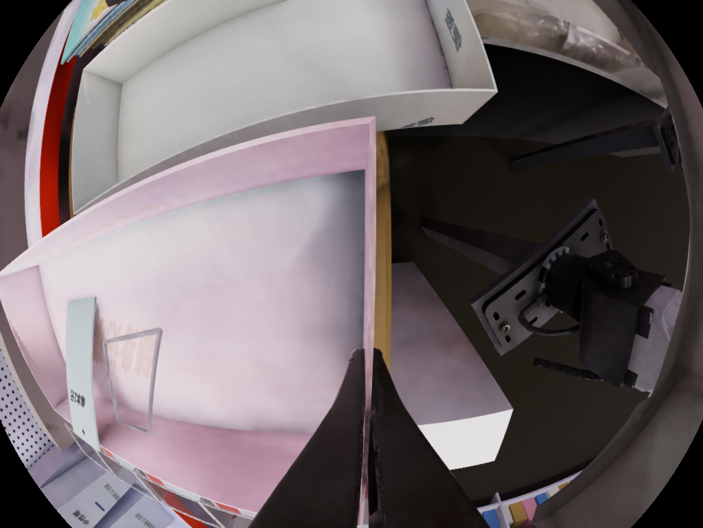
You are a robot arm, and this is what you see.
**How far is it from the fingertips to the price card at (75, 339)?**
Approx. 0.250 m.

